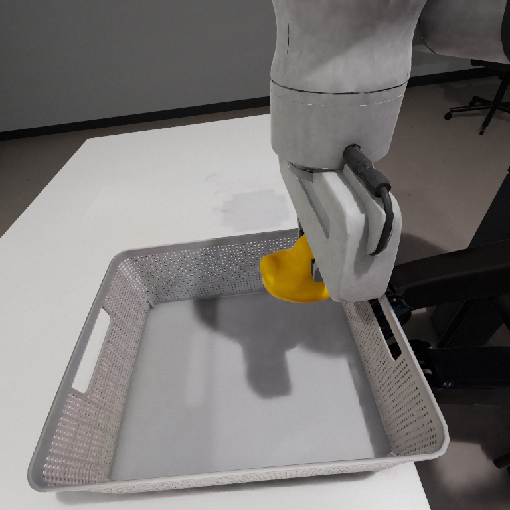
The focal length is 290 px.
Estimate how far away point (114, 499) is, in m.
0.322
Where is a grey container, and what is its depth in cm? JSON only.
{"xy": [191, 408], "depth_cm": 37.6}
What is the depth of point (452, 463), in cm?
90.2
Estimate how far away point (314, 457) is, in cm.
32.4
